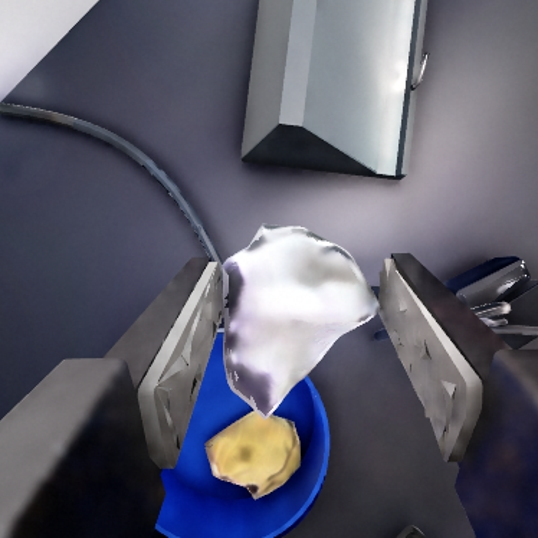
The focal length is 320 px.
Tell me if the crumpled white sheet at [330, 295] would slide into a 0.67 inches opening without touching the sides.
no
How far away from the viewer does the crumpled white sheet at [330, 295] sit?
7.1 centimeters
